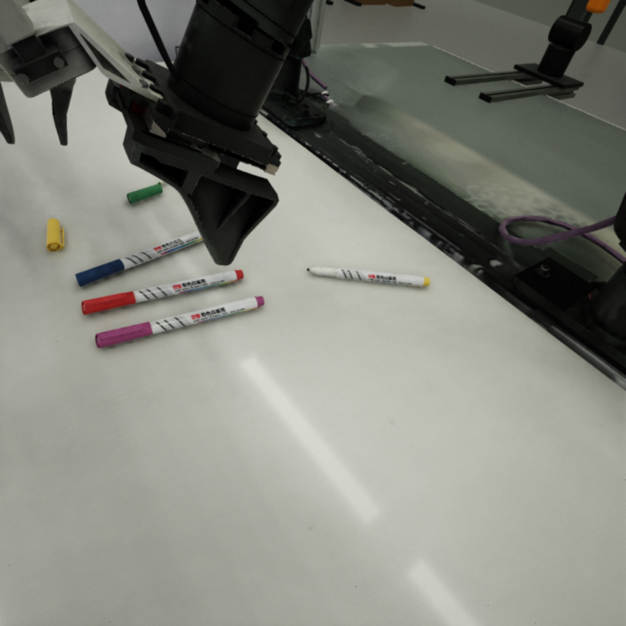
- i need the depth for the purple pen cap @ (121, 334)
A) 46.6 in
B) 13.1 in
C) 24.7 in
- B
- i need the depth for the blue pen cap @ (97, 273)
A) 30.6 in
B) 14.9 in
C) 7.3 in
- B
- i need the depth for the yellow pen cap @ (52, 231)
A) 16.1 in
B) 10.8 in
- A
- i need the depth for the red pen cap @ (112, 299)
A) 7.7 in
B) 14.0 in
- B
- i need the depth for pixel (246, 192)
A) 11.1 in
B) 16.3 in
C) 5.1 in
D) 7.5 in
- A
